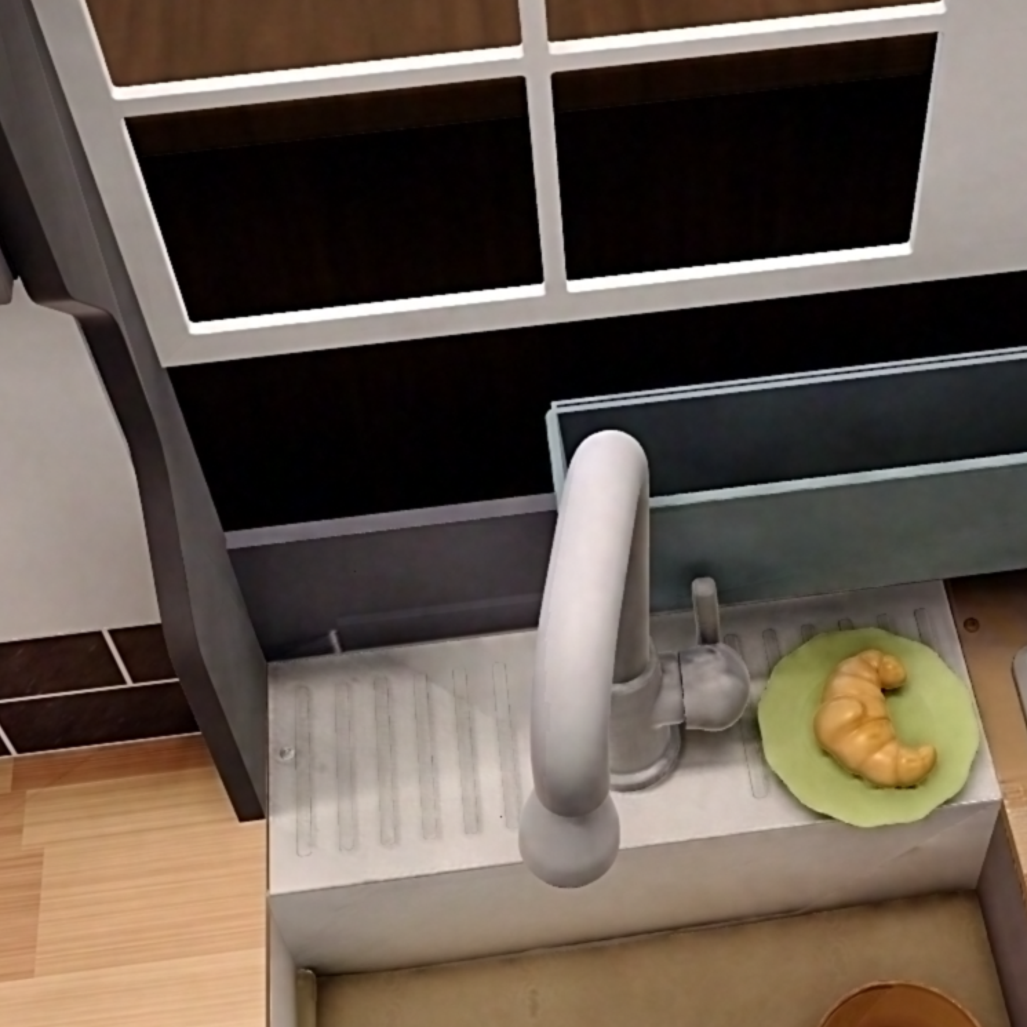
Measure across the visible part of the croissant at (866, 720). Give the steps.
Actual span: about 6.0 cm
Edge pixels: (844, 660), (892, 788)
Apparent span = sqrt((892 - 844)^2 + (788 - 660)^2) = 137 px
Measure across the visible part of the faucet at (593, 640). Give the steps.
Actual span: about 15.7 cm
Edge pixels: (563, 887), (620, 431)
Apparent span = sqrt((620 - 563)^2 + (887 - 431)^2) = 460 px
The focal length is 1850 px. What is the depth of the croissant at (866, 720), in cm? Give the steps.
Distance from the camera = focal length * actual span / apparent span = 1850 * 6.0 / 137 = 81.0 cm
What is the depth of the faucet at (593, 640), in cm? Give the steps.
Distance from the camera = focal length * actual span / apparent span = 1850 * 15.7 / 460 = 63.1 cm
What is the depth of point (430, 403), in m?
0.956
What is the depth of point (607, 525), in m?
0.607
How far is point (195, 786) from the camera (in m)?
0.822
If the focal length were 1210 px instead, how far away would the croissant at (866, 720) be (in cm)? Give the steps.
Distance from the camera = focal length * actual span / apparent span = 1210 * 6.0 / 137 = 53.0 cm
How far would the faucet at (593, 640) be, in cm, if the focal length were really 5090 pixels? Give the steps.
Distance from the camera = focal length * actual span / apparent span = 5090 * 15.7 / 460 = 173.7 cm
